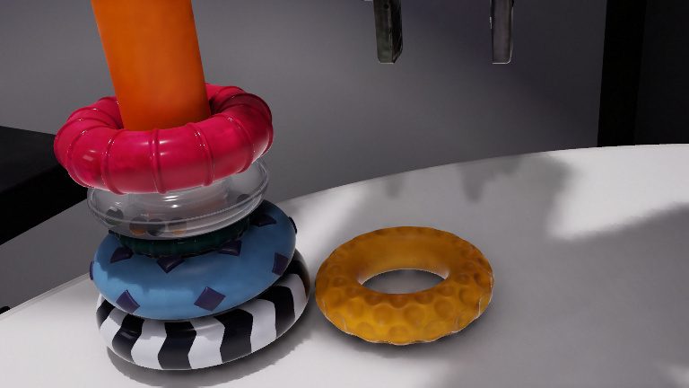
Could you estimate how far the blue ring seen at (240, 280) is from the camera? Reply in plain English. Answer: Approximately 29.9 cm.
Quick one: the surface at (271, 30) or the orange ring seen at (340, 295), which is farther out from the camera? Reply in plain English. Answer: The surface at (271, 30) lies farther out.
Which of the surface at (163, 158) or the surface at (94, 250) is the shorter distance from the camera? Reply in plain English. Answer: The surface at (163, 158) is closest.
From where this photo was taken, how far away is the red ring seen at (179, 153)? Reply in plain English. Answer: 27.2 cm.
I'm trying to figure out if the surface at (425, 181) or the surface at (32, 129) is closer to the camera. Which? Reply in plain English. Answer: The surface at (425, 181), it seems.
